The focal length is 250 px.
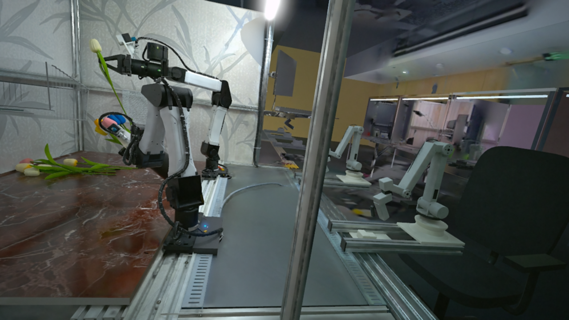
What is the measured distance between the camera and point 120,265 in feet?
1.800

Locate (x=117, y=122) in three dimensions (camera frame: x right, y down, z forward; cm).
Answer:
(-62.3, -13.8, 92.0)

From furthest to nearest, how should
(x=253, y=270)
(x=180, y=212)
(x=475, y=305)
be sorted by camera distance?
(x=475, y=305) > (x=180, y=212) > (x=253, y=270)

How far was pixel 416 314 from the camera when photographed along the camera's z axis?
531 mm

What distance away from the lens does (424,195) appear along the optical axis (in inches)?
33.23

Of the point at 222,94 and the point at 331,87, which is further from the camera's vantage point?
the point at 222,94

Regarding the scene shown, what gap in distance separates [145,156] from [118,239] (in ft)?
0.829

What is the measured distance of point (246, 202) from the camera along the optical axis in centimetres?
101.2

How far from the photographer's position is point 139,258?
1.908 ft

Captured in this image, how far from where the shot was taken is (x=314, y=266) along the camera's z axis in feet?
2.153

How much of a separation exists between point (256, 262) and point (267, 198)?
0.467 m

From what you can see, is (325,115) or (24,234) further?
(24,234)

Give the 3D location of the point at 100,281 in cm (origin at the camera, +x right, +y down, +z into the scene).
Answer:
(-37.1, 24.5, 49.8)

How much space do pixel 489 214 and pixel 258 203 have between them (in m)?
1.294

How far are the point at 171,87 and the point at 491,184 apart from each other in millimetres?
1672

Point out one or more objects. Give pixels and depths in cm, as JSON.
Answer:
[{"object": "ivory tulip", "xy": [94, 44], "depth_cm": 87.8}, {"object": "white tulip", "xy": [28, 172], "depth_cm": 94.6}, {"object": "mesh basket", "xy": [142, 123], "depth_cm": 136.5}]

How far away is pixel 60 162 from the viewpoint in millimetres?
1147

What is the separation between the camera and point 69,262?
0.538 metres
